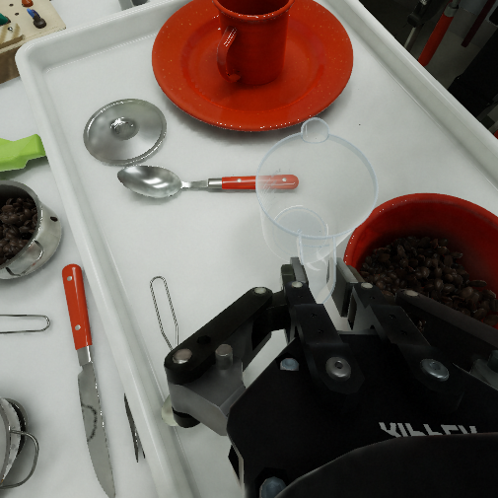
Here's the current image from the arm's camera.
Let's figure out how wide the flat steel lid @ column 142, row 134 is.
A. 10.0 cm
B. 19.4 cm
A.
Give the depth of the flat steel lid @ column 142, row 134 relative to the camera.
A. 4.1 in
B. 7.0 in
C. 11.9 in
C.
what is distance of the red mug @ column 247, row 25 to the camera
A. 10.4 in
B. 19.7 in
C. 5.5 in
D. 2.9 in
A.
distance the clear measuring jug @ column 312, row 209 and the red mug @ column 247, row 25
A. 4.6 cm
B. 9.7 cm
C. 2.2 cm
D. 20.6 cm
D.
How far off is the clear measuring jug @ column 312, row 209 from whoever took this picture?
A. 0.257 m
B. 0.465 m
A.
